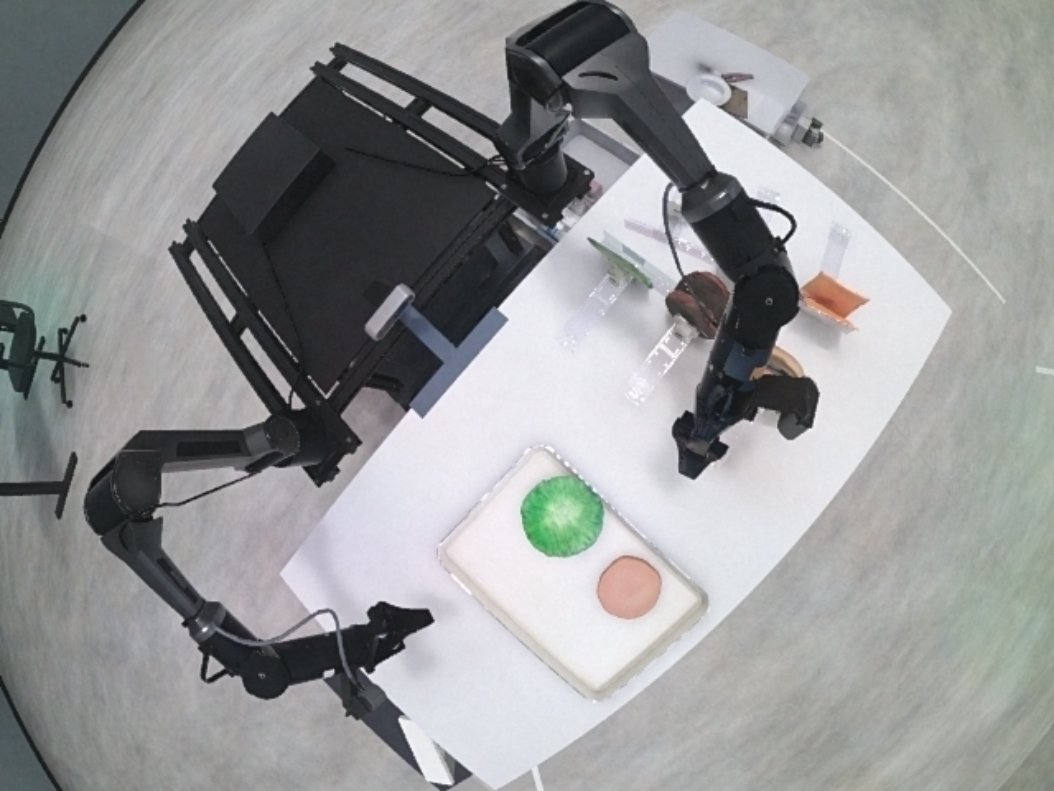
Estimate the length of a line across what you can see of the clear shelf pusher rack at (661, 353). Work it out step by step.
Physical size: about 14.0 cm
Edges: (628, 398), (688, 323)
Apparent size = sqrt((688 - 628)^2 + (398 - 323)^2) = 96 px
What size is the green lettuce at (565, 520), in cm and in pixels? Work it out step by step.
Physical size: about 11.7 cm
Edges: (533, 488), (591, 546)
Apparent size = sqrt((591 - 533)^2 + (546 - 488)^2) = 82 px
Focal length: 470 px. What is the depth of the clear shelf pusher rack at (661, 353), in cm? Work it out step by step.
Distance from the camera = focal length * physical size / apparent size = 470 * 14.0 / 96 = 68.5 cm
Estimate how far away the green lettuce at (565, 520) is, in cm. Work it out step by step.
Distance from the camera = focal length * physical size / apparent size = 470 * 11.7 / 82 = 67.1 cm
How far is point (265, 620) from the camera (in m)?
1.62
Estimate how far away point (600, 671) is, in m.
0.64
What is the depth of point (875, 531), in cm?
119.5
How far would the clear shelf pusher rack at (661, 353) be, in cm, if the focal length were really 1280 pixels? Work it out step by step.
Distance from the camera = focal length * physical size / apparent size = 1280 * 14.0 / 96 = 186.7 cm
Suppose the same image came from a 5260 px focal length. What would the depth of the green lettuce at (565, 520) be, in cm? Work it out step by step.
Distance from the camera = focal length * physical size / apparent size = 5260 * 11.7 / 82 = 750.5 cm
